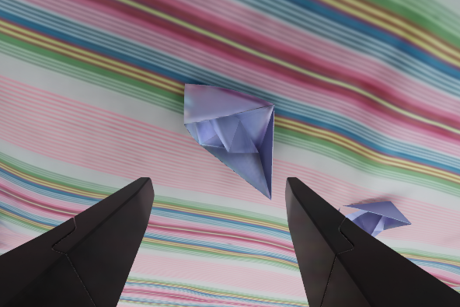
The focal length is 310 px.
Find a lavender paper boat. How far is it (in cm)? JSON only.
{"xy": [249, 148], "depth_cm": 17.4}
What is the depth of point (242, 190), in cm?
22.1
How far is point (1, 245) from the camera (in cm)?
29.5
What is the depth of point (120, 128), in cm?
17.6
